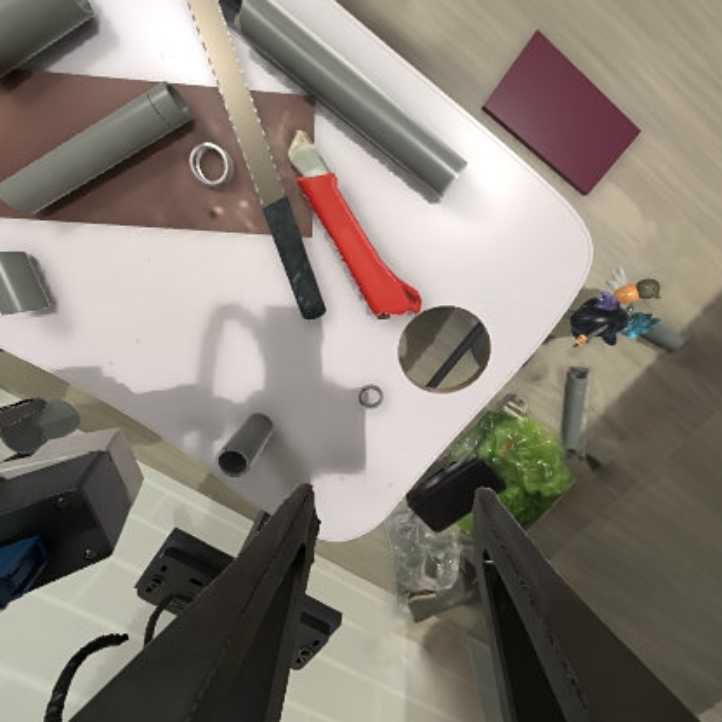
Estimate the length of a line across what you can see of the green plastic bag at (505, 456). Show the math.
True size: about 20.9 cm
Edges: (470, 429), (560, 499)
Apparent size = sqrt((560 - 470)^2 + (499 - 429)^2) = 114 px
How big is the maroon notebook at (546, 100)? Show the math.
True size: about 18.8 cm
Edges: (508, 68), (616, 160)
Apparent size = sqrt((616 - 508)^2 + (160 - 68)^2) = 142 px
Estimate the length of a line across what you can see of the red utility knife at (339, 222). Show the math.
True size: about 13.8 cm
Edges: (288, 149), (403, 313)
Apparent size = sqrt((403 - 288)^2 + (313 - 149)^2) = 200 px
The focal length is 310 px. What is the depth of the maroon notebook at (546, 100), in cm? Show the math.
Distance from the camera = focal length * true size / apparent size = 310 * 18.8 / 142 = 41.0 cm
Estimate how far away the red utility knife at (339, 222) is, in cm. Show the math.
Distance from the camera = focal length * true size / apparent size = 310 * 13.8 / 200 = 21.4 cm
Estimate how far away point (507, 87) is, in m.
0.399
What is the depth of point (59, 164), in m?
0.201
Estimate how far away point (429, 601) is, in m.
0.614
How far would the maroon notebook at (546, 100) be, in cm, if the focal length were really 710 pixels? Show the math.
Distance from the camera = focal length * true size / apparent size = 710 * 18.8 / 142 = 94.0 cm
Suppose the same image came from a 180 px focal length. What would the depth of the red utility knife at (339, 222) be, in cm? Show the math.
Distance from the camera = focal length * true size / apparent size = 180 * 13.8 / 200 = 12.4 cm
